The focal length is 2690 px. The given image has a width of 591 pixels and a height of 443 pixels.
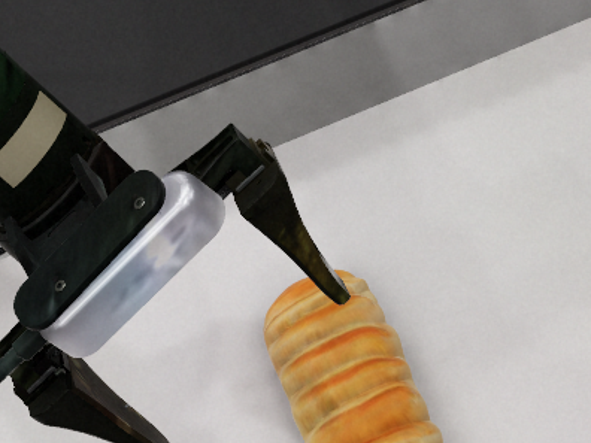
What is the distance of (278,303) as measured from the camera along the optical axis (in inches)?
54.58

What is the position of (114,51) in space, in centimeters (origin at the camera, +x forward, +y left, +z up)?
(137.5, 9.3, 8.7)

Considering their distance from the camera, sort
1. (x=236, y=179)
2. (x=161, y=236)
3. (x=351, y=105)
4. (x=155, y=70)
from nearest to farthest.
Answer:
(x=161, y=236) < (x=236, y=179) < (x=155, y=70) < (x=351, y=105)

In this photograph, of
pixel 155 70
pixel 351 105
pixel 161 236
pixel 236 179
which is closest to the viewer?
pixel 161 236

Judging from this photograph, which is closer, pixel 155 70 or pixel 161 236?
pixel 161 236

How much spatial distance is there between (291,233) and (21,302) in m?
0.133

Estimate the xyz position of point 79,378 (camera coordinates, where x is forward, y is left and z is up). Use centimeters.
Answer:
(116.8, 9.4, -6.8)

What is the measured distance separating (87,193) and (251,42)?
30.1cm

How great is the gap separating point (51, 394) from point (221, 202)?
136 millimetres

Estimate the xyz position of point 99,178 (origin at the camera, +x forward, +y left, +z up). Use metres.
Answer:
(1.115, 0.082, 0.018)

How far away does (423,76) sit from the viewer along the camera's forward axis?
1.971 m

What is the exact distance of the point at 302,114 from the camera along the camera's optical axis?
6.444ft

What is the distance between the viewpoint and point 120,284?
1.068 meters

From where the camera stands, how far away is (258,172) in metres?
1.147

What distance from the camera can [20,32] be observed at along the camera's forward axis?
1.379 m

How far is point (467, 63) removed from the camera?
1973 mm

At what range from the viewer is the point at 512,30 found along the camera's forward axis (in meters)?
1.979

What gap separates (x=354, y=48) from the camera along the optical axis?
6.489ft

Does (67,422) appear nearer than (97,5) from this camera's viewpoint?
Yes

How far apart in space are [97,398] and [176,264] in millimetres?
115

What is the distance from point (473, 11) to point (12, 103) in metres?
0.918

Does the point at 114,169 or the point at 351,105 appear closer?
the point at 114,169

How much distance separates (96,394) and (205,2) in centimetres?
28.6
